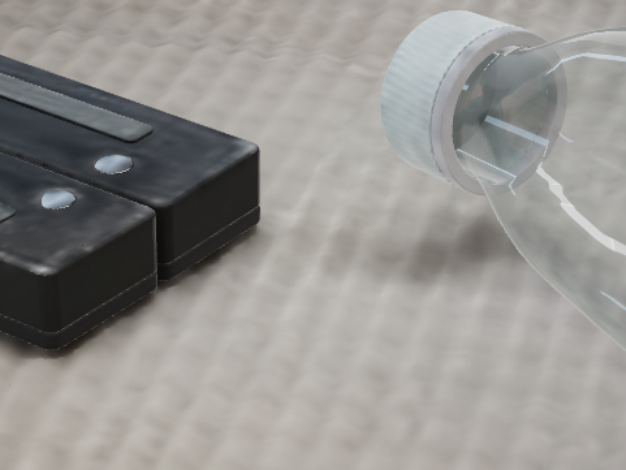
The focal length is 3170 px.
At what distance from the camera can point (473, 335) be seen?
560 millimetres

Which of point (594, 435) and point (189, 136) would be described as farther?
point (189, 136)

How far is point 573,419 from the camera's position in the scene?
53.6 centimetres

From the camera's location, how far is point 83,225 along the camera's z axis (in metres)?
0.56

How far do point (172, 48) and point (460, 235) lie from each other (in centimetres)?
9.9

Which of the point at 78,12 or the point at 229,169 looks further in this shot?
the point at 78,12

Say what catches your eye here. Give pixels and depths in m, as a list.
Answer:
- black folding stand [74,195]: 0.571 m

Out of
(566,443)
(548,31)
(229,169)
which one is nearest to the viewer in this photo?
(566,443)

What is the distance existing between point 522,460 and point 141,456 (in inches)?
2.49

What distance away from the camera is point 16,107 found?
0.60 m

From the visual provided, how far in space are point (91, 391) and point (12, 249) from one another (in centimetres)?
3.0

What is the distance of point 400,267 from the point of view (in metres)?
0.58

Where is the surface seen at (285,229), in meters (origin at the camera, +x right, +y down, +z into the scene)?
(-0.005, -0.001, 0.596)

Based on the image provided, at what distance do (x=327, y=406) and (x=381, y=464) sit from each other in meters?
0.02

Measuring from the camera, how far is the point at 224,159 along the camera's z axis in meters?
0.58

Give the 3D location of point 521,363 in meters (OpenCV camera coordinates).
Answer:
(0.036, 0.022, 0.553)

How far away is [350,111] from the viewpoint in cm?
64.1

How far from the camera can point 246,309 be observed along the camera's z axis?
569 mm
